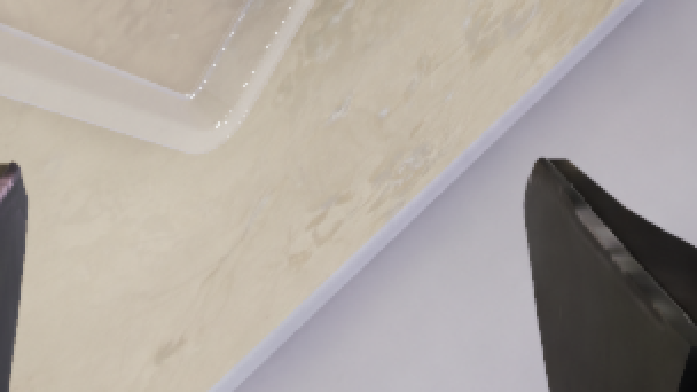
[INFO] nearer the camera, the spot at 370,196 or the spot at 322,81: The spot at 322,81.
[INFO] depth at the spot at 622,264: 158 mm.
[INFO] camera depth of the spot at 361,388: 682 mm.
